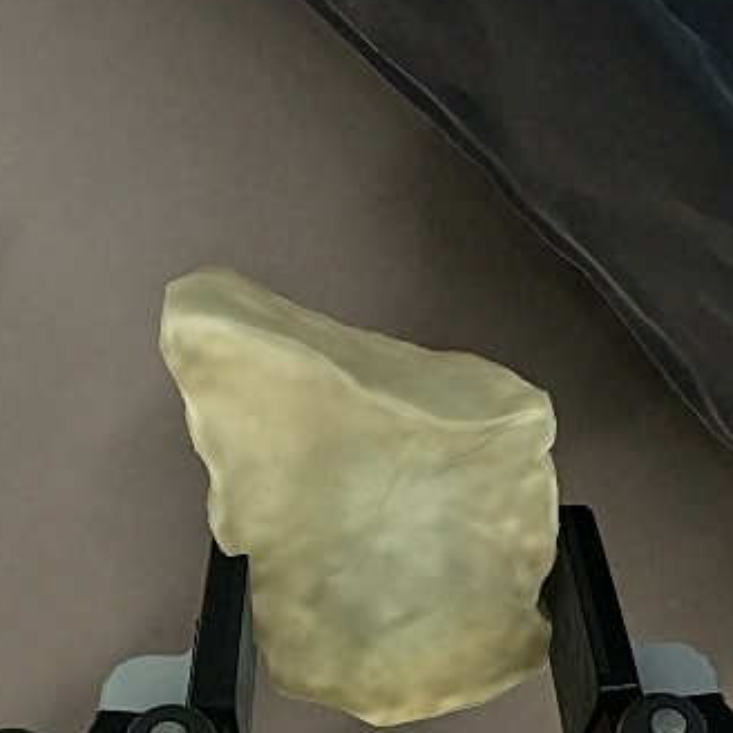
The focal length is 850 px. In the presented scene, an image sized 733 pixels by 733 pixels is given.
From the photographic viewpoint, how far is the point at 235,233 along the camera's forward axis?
18.3 centimetres

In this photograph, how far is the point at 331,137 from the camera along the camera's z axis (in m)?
0.18

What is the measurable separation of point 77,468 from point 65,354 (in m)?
0.03

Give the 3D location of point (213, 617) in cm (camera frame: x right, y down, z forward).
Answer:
(-2.1, 3.6, 11.5)

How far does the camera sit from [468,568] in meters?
0.13

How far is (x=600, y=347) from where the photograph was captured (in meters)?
0.21

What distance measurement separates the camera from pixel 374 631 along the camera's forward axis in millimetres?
133

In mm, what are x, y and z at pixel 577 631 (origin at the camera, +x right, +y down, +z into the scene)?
(31, 39, 118)

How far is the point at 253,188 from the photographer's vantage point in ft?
0.60

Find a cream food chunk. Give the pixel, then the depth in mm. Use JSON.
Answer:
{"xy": [387, 613], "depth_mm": 133}

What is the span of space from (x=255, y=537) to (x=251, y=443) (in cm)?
1.5

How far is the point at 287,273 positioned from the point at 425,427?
0.08 m

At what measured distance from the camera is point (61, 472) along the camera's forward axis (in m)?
0.18

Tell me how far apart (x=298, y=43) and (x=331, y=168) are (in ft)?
0.10

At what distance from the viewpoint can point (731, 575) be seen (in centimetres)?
22.8
